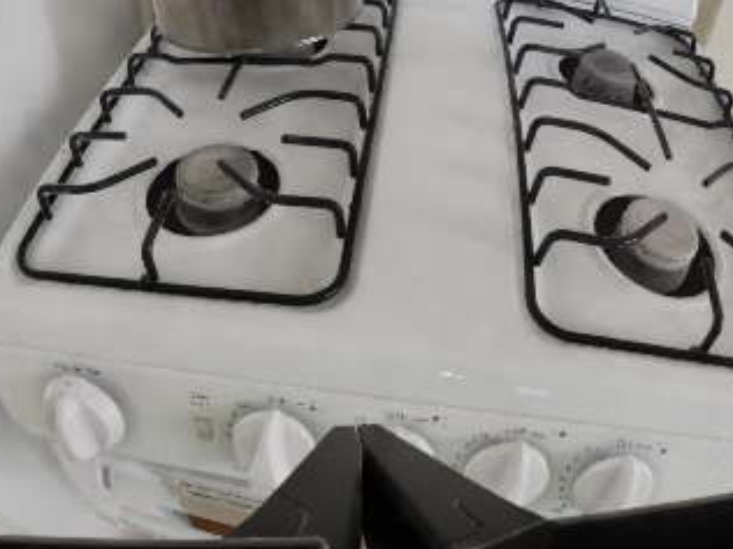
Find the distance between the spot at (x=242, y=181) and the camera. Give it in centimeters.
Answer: 35.9 cm
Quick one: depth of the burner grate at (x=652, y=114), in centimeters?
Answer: 43.3 cm
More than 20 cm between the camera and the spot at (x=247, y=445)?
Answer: Yes
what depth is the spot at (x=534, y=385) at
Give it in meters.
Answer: 0.314 m
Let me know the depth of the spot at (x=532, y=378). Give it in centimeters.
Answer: 31.4 cm
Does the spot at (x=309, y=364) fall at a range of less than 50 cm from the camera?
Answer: Yes
